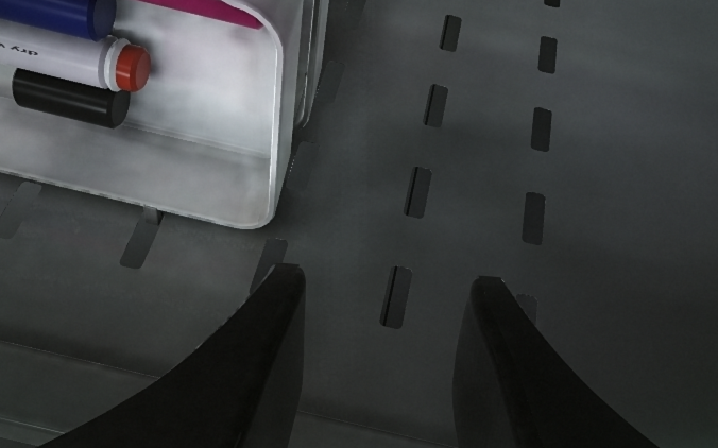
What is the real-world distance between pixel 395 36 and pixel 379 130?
0.049 meters

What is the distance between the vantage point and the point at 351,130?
248mm

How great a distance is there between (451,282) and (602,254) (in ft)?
0.173

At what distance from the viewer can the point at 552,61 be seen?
0.764m

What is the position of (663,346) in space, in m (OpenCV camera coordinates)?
(0.092, 0.037, 0.213)

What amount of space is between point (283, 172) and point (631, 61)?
0.520ft

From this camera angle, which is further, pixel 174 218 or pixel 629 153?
pixel 629 153

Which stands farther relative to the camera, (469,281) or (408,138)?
(408,138)

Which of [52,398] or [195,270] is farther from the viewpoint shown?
[195,270]

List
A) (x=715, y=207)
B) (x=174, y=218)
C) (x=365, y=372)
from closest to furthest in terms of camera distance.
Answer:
(x=365, y=372) < (x=174, y=218) < (x=715, y=207)

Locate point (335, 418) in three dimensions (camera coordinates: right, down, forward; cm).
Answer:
(-0.6, 5.3, 19.2)

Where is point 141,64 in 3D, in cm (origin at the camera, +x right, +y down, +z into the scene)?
(-6.2, -4.5, 20.2)

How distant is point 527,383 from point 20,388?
14.1 centimetres

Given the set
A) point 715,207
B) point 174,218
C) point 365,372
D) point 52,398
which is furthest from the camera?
point 715,207

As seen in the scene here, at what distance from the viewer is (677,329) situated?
8.54 inches

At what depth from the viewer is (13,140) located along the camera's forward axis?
226mm

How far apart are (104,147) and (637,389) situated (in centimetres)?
18.0

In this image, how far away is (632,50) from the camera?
0.286 meters

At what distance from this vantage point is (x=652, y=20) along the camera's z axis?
11.74 inches

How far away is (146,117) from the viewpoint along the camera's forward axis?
23.0 cm

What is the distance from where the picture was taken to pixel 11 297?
0.665 ft

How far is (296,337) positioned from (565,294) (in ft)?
0.428

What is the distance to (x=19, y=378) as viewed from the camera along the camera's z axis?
18.0cm
